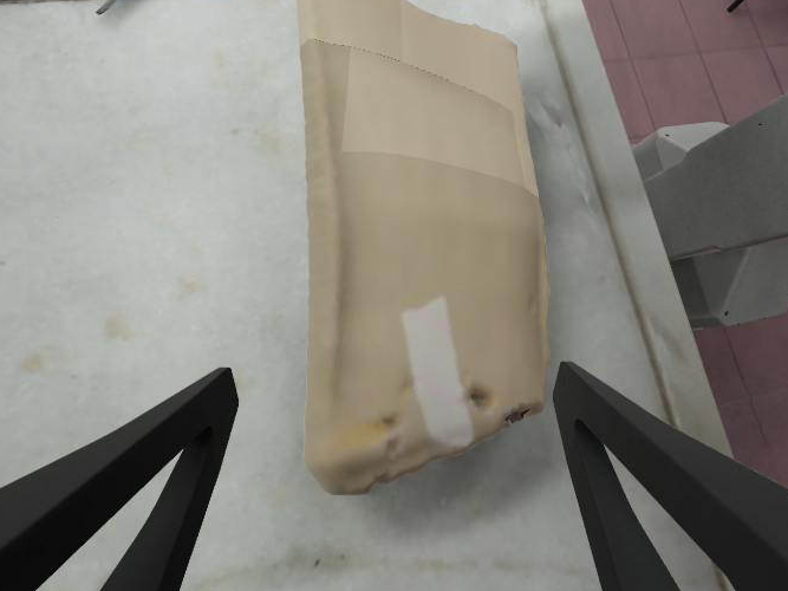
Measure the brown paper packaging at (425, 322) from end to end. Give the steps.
Physical size ≈ 16.4 cm
Endpoints: (424, 71), (427, 464)
Apparent size = sqrt((427 - 424)^2 + (464 - 71)^2) = 393 px
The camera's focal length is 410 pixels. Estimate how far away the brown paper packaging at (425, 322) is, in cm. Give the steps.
Distance = focal length * physical size / apparent size = 410 * 16.4 / 393 = 17.1 cm
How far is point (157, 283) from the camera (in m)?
0.217
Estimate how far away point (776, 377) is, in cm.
128.0
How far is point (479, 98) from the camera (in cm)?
19.6
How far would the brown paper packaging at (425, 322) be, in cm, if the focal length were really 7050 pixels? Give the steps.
Distance = focal length * physical size / apparent size = 7050 * 16.4 / 393 = 294.2 cm
